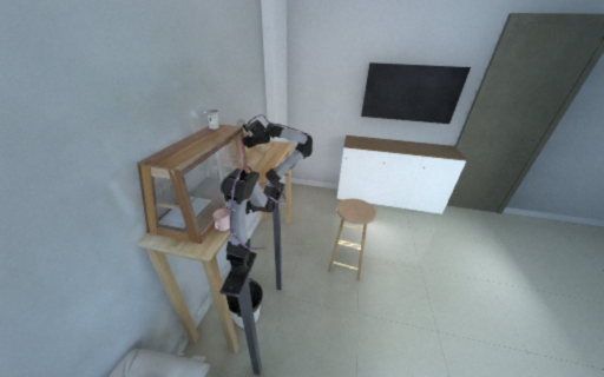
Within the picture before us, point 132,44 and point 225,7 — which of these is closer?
point 132,44

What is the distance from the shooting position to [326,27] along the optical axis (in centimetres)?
244.5

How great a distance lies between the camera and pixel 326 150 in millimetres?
3168

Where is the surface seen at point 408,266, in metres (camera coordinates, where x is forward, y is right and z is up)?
(2.263, 1.055, -0.775)

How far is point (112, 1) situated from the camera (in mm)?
859

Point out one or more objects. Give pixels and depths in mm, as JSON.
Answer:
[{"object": "wooden display cabinet", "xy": [164, 204], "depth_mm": 1029}, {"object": "stool", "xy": [361, 211], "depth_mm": 1885}]

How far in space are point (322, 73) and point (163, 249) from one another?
8.062 feet

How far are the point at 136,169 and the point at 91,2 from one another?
0.61 meters

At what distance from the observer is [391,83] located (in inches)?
100.03

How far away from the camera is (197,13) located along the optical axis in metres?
1.30

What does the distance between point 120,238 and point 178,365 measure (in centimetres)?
67.0

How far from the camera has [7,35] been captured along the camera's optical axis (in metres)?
0.62

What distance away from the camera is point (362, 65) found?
8.370 ft

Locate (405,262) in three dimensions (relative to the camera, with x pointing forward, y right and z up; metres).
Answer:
(2.311, 1.041, -0.744)

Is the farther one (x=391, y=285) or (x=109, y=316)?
(x=391, y=285)

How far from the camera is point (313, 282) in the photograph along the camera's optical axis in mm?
2087

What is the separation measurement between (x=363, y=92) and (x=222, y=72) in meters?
1.71

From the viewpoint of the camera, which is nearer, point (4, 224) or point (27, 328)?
point (4, 224)
